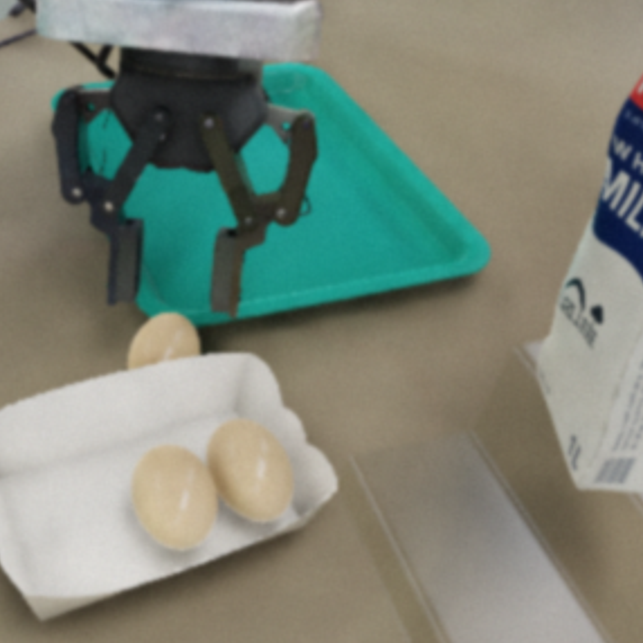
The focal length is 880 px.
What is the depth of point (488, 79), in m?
0.914
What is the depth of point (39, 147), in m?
0.748
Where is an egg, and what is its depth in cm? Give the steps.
Location: (162, 504)
Endpoints: (174, 445), (174, 548)
Size in the image = 548 - 445 = 103 px
True size ≈ 5.1 cm
Distance from the camera = focal length · true size / size in the image = 880 · 5.1 / 103 = 43.6 cm
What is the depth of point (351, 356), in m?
0.575
